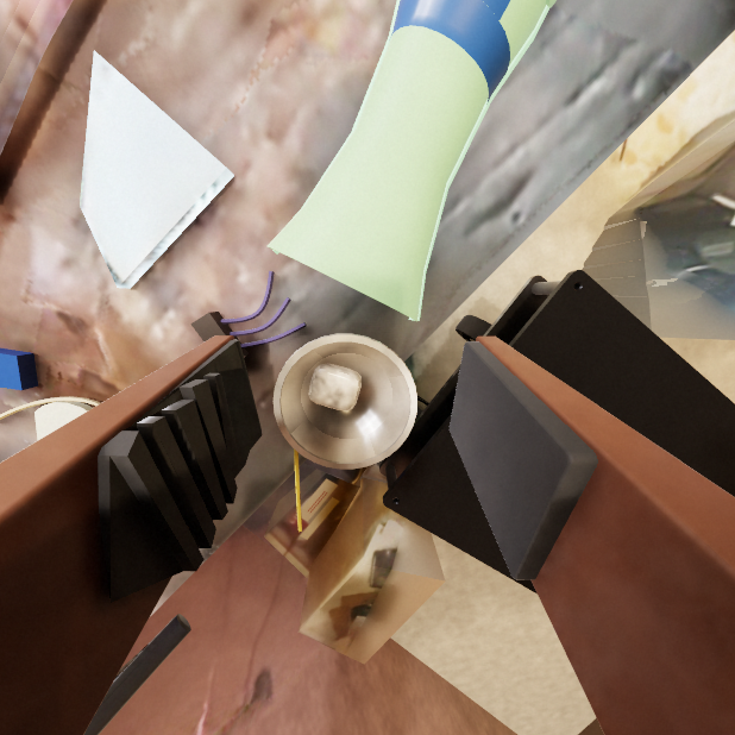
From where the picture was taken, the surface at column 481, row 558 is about 495 millimeters away.
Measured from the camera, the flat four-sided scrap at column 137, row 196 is 64 millimeters away.
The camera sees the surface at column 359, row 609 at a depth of 597 millimeters.
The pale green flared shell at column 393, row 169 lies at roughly 57 millimeters from the camera.
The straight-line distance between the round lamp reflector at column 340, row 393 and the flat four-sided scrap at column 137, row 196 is 68 millimeters.
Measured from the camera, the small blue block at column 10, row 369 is 74 millimeters away.
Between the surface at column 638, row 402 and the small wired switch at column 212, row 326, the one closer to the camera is the small wired switch at column 212, row 326.
